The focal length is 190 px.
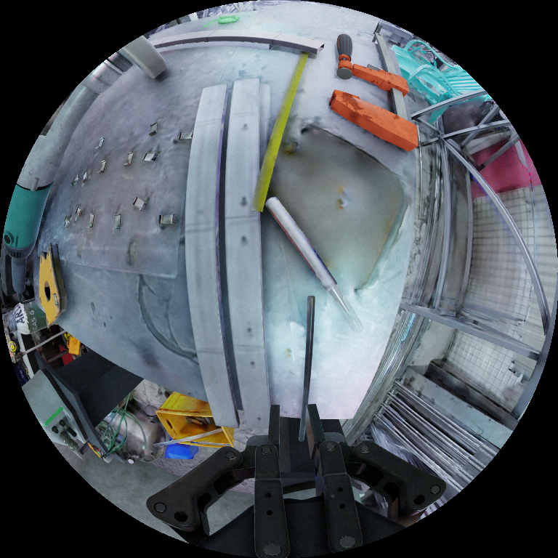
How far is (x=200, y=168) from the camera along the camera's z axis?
128 mm

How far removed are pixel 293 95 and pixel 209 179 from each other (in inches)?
4.51

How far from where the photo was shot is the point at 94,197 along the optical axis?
0.137 metres

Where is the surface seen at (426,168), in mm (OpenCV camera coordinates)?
(1039, -773, 914)

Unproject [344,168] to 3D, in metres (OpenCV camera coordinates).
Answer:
(0.056, -0.094, 0.138)

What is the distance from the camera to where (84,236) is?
0.142 meters

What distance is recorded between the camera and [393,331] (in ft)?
3.459

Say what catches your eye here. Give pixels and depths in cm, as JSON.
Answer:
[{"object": "long yellow strip", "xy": [280, 126], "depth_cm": 12.4}, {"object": "orange bar clamp", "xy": [355, 110], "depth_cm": 11.3}, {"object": "thin metal rod", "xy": [307, 375], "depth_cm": 15.3}, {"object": "metal profile", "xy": [210, 306], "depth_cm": 14.1}, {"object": "yellow-orange welding magnet", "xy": [64, 296], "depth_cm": 14.5}]

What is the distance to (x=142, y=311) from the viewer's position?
153mm

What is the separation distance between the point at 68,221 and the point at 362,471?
388 millimetres

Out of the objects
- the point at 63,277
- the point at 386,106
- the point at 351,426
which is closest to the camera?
the point at 386,106

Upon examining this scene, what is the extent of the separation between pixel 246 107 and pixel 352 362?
25.1cm

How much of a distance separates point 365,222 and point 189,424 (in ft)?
5.380

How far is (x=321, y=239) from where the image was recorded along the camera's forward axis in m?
0.146

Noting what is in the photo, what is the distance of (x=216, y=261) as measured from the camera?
0.453ft

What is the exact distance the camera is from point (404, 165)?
13.6 centimetres

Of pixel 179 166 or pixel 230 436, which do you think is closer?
pixel 179 166

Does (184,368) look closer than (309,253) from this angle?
No
